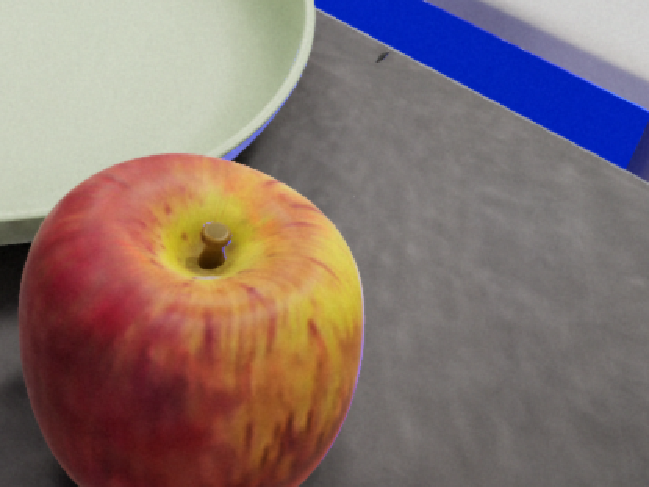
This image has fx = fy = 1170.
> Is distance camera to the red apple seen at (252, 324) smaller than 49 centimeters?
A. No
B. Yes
B.
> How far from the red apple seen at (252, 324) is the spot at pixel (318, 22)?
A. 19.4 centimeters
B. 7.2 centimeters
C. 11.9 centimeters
A.
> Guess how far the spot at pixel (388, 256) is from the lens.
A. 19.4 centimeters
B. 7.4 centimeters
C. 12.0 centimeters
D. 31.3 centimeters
D.
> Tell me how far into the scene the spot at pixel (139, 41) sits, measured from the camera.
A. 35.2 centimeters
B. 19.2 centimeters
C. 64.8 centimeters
A.
